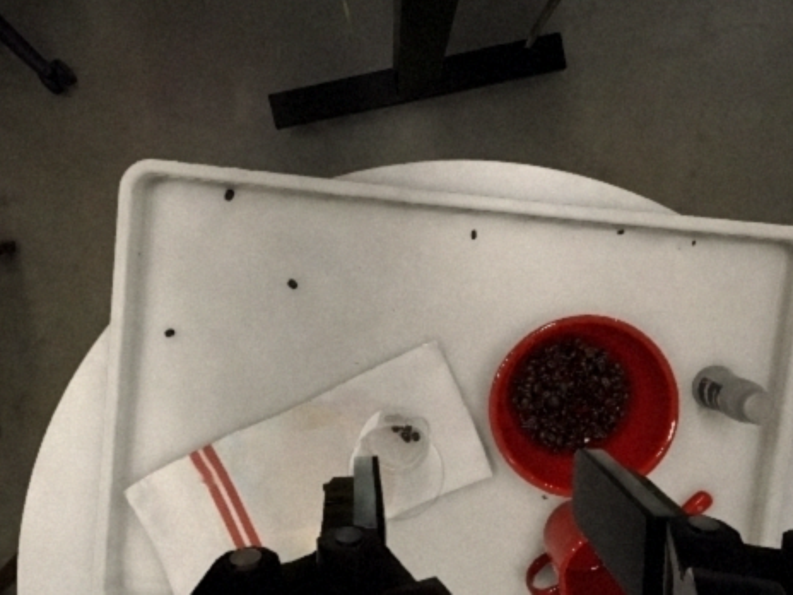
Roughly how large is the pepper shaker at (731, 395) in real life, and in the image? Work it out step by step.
True size ≈ 7.5 cm
Edges: (695, 377), (773, 417)
Apparent size = √((773 − 695)² + (417 − 377)²) = 88 px
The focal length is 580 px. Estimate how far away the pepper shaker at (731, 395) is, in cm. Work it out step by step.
Distance from the camera = focal length × true size ÷ apparent size = 580 × 7.5 ÷ 88 = 49.4 cm
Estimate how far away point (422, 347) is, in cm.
56.0
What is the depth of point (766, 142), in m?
1.239
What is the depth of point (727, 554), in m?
0.102
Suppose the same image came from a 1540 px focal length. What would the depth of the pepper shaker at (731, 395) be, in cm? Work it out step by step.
Distance from the camera = focal length × true size ÷ apparent size = 1540 × 7.5 ÷ 88 = 131.2 cm
